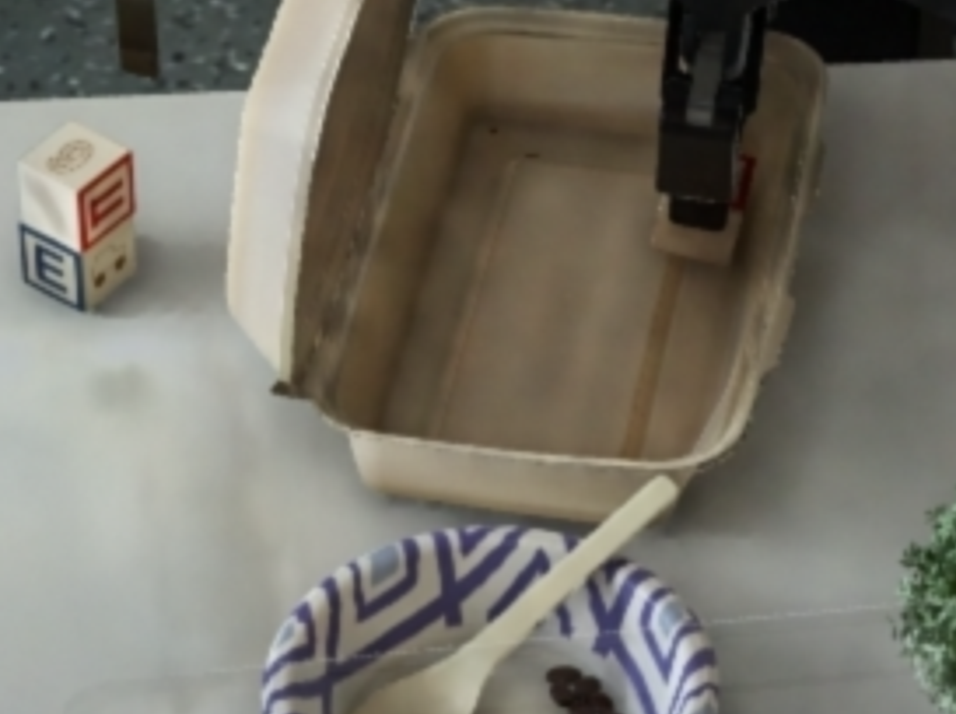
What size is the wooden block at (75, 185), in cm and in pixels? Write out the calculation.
Physical size ~ 4.7 cm
Edge pixels: (18, 157), (129, 213)
Size in pixels = sqrt((129 - 18)**2 + (213 - 157)**2) = 124 px
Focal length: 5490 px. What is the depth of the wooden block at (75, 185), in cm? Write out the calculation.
Distance from the camera = focal length * physical size / size in pixels = 5490 * 4.7 / 124 = 208.1 cm
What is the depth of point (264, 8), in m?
3.283
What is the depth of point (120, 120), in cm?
208.2
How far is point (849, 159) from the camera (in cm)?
206.9
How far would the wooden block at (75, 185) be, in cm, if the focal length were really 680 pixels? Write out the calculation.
Distance from the camera = focal length * physical size / size in pixels = 680 * 4.7 / 124 = 25.8 cm
